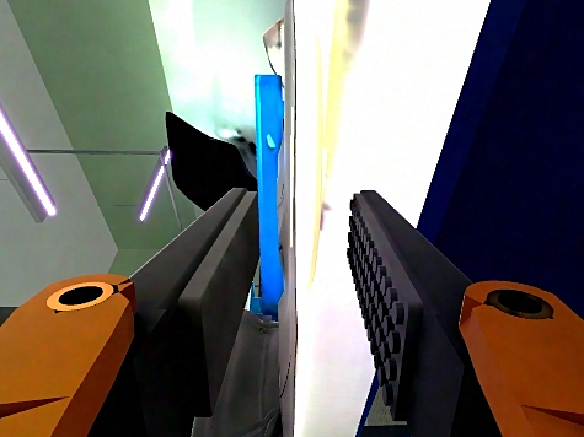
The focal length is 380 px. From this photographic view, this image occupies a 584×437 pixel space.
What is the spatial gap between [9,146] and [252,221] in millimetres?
1813

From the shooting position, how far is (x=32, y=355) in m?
0.03

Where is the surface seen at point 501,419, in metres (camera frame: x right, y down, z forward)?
(0.016, 0.015, 0.027)

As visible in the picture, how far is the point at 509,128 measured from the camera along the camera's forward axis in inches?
17.46

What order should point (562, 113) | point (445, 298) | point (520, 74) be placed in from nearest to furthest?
1. point (445, 298)
2. point (520, 74)
3. point (562, 113)

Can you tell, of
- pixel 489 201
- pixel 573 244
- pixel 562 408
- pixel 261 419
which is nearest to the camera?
pixel 562 408

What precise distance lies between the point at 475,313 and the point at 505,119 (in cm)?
47.8

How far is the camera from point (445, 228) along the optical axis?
546 millimetres

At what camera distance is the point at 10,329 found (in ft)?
0.11

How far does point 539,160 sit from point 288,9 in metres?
0.35

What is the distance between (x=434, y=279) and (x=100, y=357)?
0.139ft

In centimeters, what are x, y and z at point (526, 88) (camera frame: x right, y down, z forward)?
(25.5, -13.9, 41.4)

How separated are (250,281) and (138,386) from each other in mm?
56

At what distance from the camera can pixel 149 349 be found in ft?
0.13

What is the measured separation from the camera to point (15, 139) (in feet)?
5.12

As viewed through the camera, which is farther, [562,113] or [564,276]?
[564,276]

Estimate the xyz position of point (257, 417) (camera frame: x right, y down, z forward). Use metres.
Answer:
(-0.075, 0.435, 0.791)

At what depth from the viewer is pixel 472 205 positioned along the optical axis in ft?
1.70

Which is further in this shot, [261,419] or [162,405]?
[261,419]

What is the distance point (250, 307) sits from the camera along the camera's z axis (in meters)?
1.12

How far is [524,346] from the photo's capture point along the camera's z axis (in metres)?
0.03

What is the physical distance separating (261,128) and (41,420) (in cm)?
100.7

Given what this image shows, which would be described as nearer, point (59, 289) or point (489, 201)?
point (59, 289)
